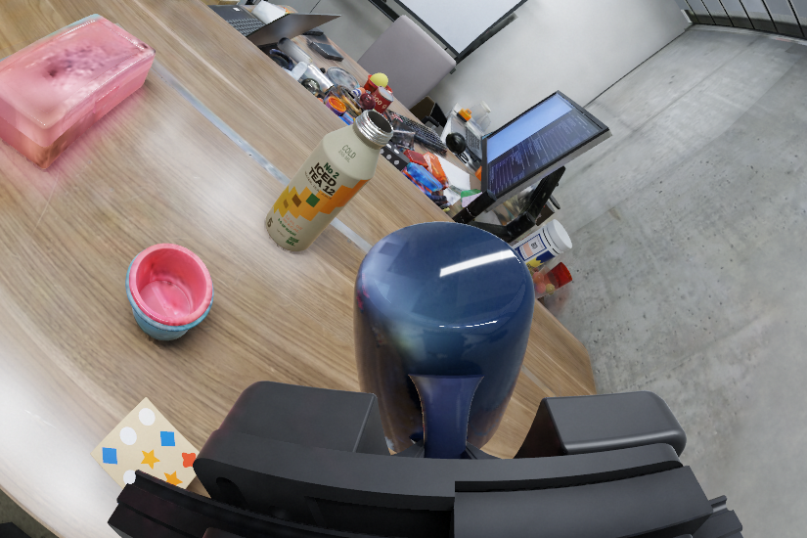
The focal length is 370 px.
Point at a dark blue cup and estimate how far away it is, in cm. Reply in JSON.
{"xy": [425, 374], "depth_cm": 12.3}
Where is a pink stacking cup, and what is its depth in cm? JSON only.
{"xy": [169, 299], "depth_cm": 25.1}
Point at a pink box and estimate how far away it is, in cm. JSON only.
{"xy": [91, 74], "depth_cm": 21.2}
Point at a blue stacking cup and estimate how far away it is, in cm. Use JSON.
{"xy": [159, 328], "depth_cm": 20.3}
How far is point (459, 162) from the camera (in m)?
1.45
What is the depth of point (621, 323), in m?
0.96
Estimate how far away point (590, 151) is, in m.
1.77
